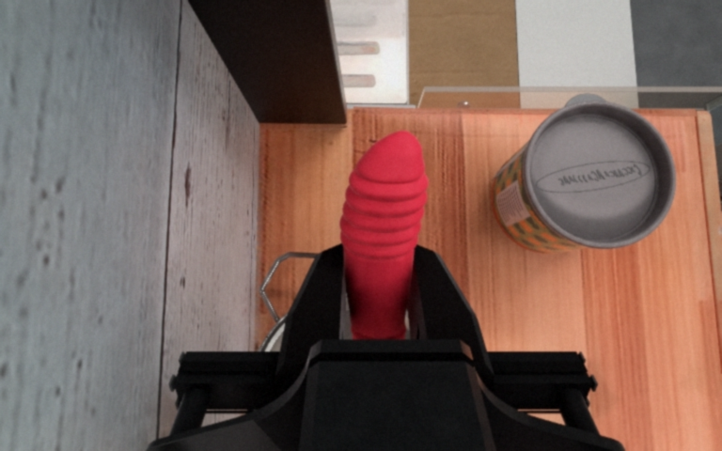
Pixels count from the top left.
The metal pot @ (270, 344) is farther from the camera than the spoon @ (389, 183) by 10.3 centimetres.
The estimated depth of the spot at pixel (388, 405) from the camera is 7.2 centimetres.
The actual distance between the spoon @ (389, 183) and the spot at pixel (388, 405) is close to 6.0 centimetres.
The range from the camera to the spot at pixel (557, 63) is 39.9 centimetres.
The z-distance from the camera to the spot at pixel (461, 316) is 11.8 centimetres.
